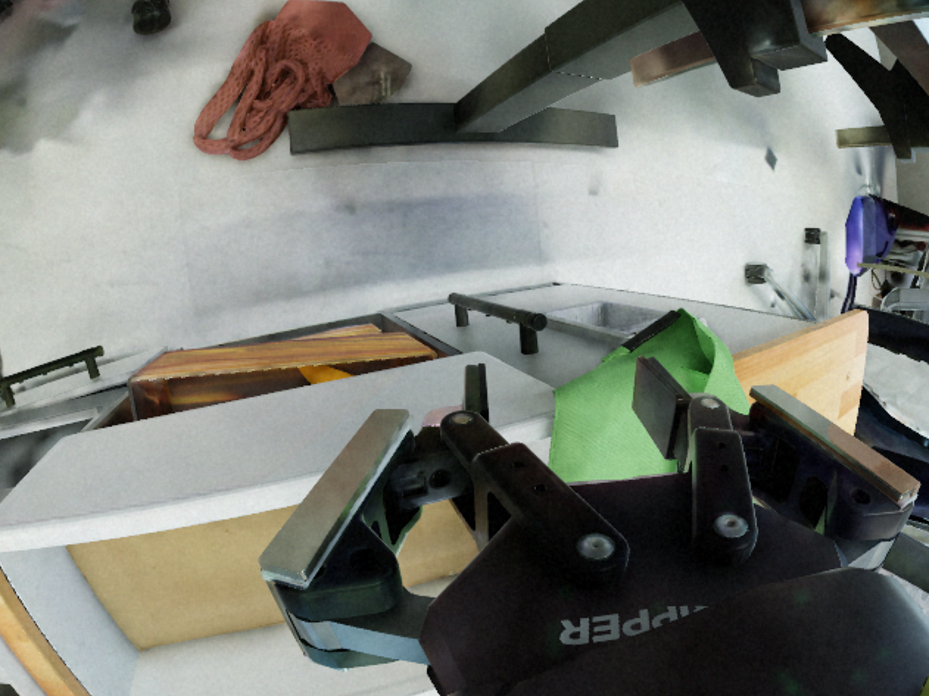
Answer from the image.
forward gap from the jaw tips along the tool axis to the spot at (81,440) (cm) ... 5
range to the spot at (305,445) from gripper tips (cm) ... 14
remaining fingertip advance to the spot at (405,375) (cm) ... 14
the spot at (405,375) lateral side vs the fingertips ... left
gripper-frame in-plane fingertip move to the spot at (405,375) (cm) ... left 8; down 6
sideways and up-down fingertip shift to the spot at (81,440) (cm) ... left 31; down 8
